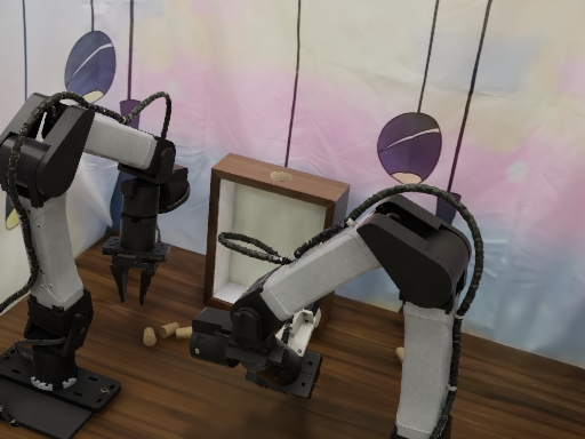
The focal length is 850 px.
* **range to pixel (97, 352) (meters):** 1.38
* **depth at pixel (146, 319) (meters):** 1.48
* **further back: pixel (10, 378) or pixel (443, 437):** pixel (10, 378)
* **nearer the camera, pixel (232, 354) or pixel (336, 300):** pixel (232, 354)
* **range to pixel (88, 394) (meters):** 1.27
